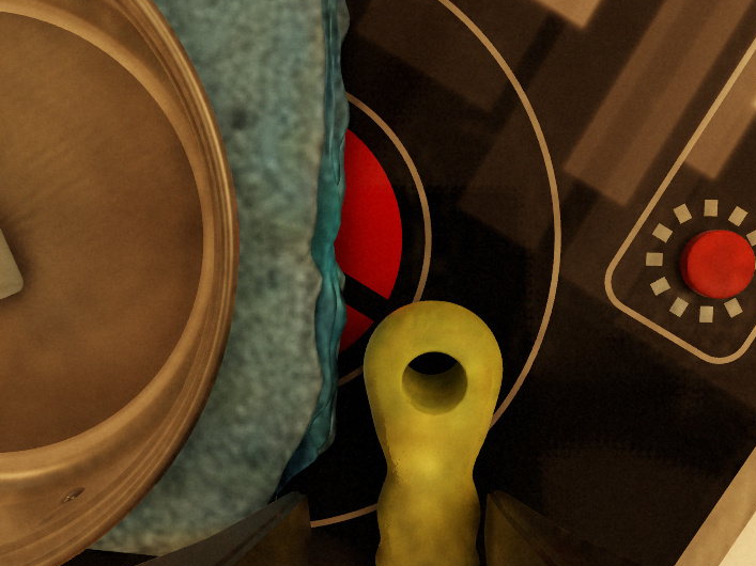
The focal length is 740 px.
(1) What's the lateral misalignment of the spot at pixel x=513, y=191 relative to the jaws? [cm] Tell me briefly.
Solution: 2 centimetres right, roughly.
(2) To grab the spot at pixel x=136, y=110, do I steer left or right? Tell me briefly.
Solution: Looks like left.
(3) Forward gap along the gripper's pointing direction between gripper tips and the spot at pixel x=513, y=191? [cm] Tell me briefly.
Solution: 4 centimetres in the pointing direction.
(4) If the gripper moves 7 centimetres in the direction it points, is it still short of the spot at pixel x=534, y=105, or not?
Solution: No.
